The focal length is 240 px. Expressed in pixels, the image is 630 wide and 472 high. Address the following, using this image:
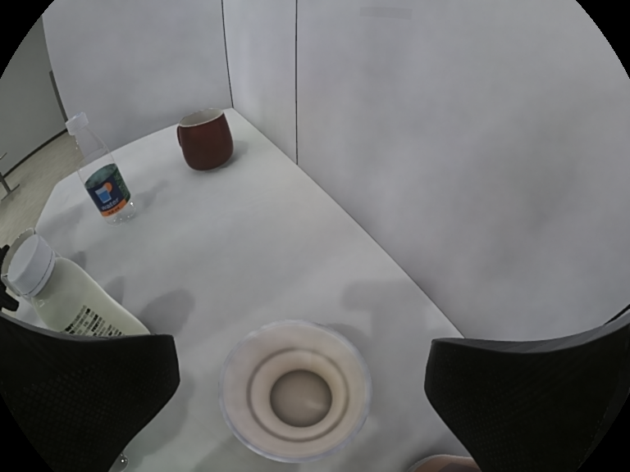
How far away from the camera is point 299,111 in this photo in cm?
30.7

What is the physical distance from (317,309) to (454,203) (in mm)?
151

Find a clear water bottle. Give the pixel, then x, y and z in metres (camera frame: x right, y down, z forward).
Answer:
[111, 199], at (-0.284, -0.051, 0.254)

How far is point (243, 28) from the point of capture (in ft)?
1.146

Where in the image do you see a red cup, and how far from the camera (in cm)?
[206,141], 33.1 cm

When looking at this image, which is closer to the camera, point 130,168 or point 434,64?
point 434,64

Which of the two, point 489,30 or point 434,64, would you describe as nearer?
point 489,30

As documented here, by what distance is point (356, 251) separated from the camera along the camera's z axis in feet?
0.871

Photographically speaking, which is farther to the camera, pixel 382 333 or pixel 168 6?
pixel 168 6

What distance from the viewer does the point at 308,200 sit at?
32.3 centimetres

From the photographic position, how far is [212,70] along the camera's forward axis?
1.663 ft

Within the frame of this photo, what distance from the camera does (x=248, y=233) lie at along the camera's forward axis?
0.925ft

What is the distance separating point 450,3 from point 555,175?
12.5 centimetres

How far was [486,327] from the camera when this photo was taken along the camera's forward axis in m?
0.167

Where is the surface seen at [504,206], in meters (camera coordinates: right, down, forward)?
(0.125, -0.020, 0.125)

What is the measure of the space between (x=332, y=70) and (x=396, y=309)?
0.253 meters

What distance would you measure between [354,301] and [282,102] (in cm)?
31.0

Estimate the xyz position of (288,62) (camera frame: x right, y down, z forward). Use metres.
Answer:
(-0.037, -0.242, 0.277)

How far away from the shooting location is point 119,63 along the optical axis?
367 mm
